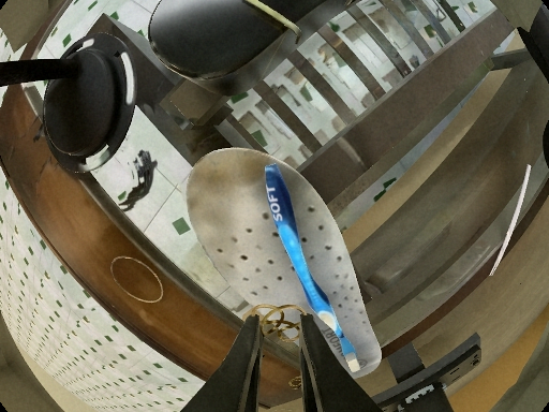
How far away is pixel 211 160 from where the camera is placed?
11.5 centimetres

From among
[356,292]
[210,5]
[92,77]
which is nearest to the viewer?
[210,5]

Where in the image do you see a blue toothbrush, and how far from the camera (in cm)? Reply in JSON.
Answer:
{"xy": [273, 181], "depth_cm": 11.0}

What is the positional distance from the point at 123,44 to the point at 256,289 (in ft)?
0.583

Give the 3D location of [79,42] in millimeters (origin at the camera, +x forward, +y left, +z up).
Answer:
(90, 133, 112)

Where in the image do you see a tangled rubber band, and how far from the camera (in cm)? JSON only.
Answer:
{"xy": [292, 324], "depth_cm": 9.1}

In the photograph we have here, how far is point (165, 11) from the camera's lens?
60 millimetres

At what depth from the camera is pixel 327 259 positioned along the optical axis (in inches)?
5.28

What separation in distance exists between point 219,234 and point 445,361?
12.31 inches

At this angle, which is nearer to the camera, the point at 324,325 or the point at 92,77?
the point at 92,77

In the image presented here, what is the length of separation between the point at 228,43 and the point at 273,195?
0.070 m

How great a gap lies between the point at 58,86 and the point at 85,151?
5.5 cm

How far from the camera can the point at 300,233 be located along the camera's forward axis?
12.8 cm

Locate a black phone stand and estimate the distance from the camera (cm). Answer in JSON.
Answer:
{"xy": [77, 84], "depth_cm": 9.3}

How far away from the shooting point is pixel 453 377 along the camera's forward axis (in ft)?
0.615

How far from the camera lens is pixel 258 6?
0.061 m

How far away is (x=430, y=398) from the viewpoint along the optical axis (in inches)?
6.68

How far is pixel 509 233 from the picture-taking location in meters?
0.135

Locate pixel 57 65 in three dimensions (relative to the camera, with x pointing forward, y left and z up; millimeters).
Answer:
(74, 125, 81)

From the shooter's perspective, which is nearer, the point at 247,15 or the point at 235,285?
the point at 247,15
